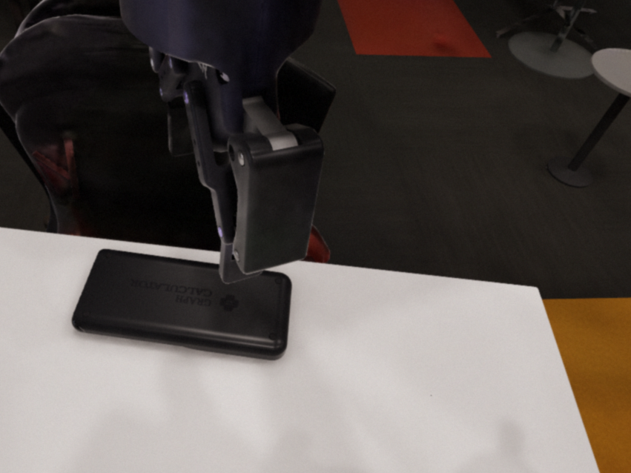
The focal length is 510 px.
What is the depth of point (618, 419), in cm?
117.1
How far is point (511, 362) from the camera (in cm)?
46.4
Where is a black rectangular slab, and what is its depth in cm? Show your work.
Location: (222, 319)
Edge pixels: (83, 289), (289, 318)
Span in the image = √((289 - 83)² + (318 - 289)²) = 208 px
Physical span ≈ 18.9 cm
Distance = focal length · physical span / span in the image = 510 · 18.9 / 208 = 46.3 cm
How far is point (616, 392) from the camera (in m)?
1.22
